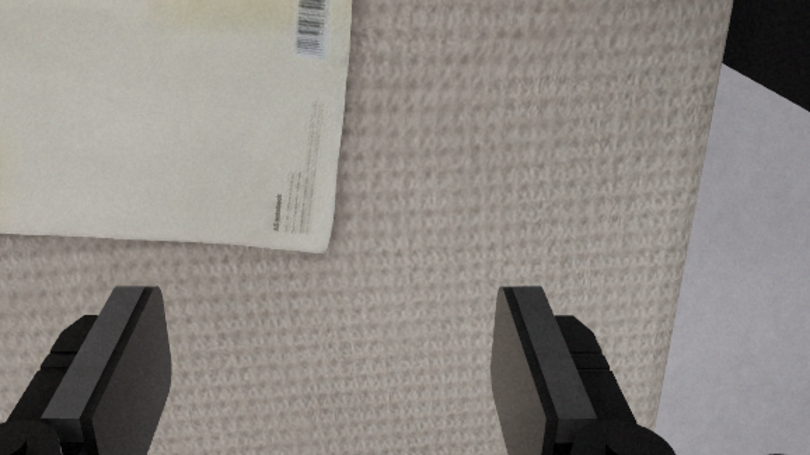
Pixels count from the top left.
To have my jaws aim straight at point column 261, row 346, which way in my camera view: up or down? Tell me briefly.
Down, in the camera frame.
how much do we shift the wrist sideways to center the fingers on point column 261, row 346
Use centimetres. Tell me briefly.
Looks like 5.0 cm left.
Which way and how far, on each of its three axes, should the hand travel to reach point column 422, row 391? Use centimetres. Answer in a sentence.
Travel 4.1 cm right, 20.8 cm down and 25.3 cm forward.
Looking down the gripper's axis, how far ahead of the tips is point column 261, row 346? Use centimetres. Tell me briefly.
Still 24.7 cm.
